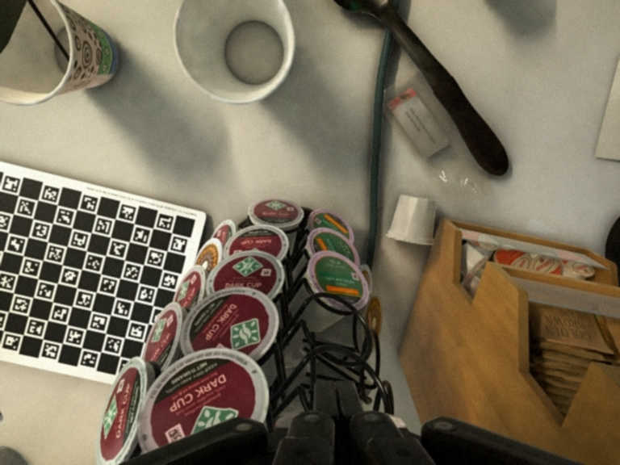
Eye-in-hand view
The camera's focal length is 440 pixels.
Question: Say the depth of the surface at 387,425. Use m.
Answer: 0.116 m

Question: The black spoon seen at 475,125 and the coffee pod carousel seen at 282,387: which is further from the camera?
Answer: The black spoon

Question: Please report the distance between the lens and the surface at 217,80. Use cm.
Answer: 37.1 cm

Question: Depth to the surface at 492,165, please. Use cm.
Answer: 44.1 cm

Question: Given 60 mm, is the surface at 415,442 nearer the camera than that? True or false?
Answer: False

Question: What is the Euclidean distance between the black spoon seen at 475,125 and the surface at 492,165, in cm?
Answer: 4.9 cm

